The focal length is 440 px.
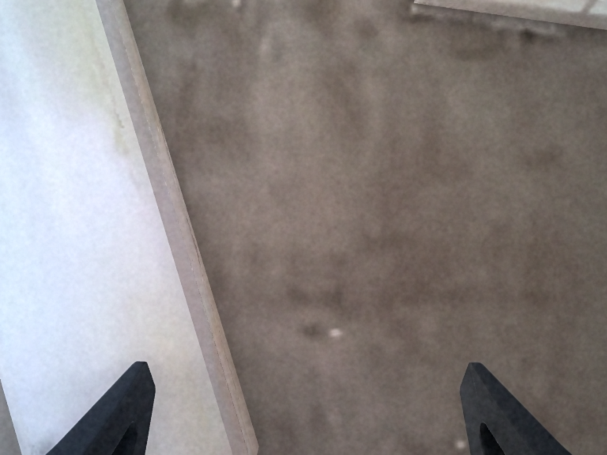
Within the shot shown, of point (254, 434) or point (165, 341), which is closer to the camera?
point (165, 341)

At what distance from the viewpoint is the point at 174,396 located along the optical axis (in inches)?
6.53

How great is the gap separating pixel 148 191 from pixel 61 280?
1.86 inches

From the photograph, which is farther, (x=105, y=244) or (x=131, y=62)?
(x=131, y=62)

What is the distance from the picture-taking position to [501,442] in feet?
0.337

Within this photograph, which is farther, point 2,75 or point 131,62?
point 131,62

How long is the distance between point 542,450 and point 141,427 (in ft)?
0.316

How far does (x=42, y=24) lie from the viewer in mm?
171

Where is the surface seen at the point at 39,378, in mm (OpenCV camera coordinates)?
(-100, 57, 166)

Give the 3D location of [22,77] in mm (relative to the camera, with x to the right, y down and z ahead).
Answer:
(-108, -58, 170)

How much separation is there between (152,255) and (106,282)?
2.0cm

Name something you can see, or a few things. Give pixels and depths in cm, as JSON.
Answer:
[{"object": "wooden board", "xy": [234, 386], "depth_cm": 19.7}]

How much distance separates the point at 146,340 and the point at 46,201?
2.58 inches

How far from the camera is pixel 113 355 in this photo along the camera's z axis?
0.167m

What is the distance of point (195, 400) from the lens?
166mm

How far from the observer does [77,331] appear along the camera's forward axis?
16.7cm

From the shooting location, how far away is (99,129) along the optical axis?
0.555 feet

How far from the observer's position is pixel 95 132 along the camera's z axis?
169 millimetres
